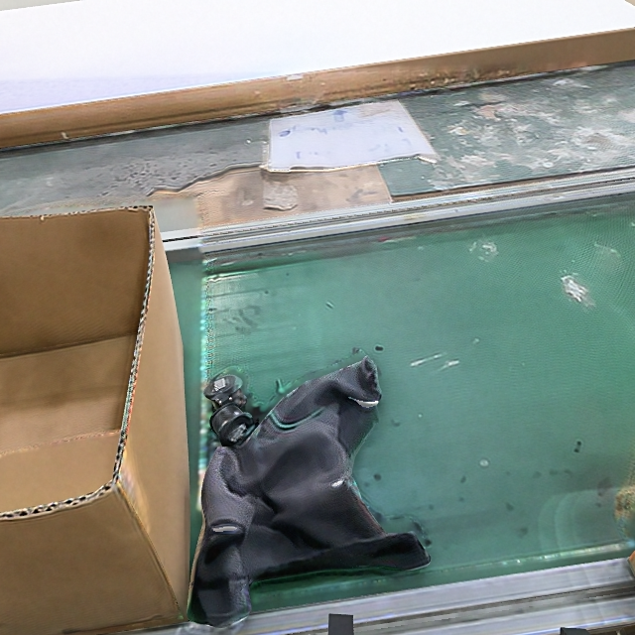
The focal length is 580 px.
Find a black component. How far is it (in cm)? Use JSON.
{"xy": [216, 392], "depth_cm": 53.2}
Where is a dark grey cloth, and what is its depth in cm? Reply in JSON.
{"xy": [269, 529], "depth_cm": 44.3}
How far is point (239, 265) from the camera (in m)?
0.71
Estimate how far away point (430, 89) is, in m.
1.01
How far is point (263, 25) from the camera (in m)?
1.13
